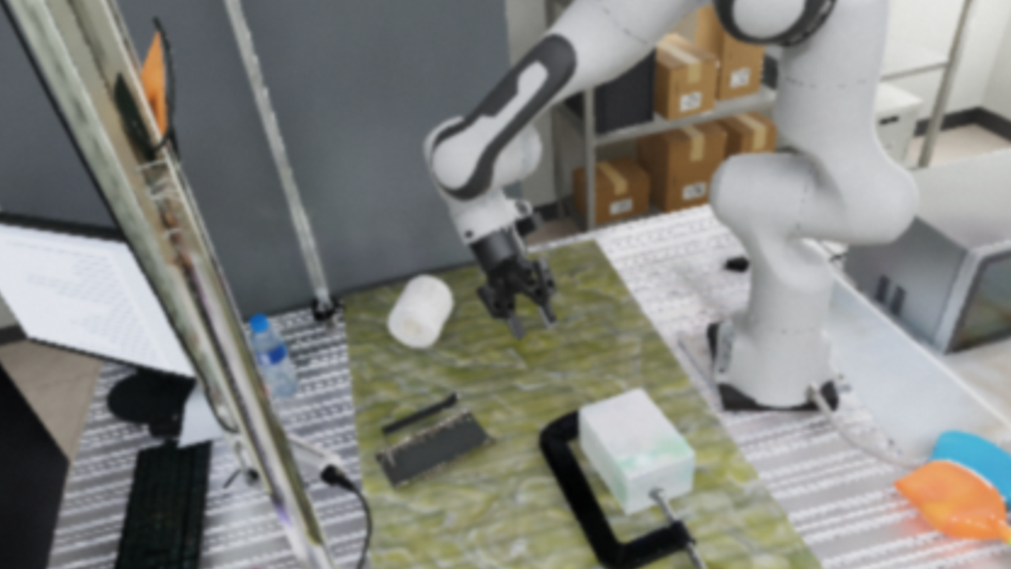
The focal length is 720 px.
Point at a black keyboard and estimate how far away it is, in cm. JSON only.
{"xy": [176, 511], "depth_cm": 118.7}
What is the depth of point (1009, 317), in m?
1.307
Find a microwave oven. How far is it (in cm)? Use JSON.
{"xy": [992, 246], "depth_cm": 122.6}
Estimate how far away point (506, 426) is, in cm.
124.8
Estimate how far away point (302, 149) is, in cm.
141.1
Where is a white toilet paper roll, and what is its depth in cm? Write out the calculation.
Pixel: (426, 302)
Opposite edges: (404, 345), (436, 279)
Apparent size = sqrt((436 - 404)^2 + (345 - 279)^2) = 73 px
Real size: about 14.7 cm
Depth = focal length * real size / apparent size = 720 * 14.7 / 73 = 145.0 cm
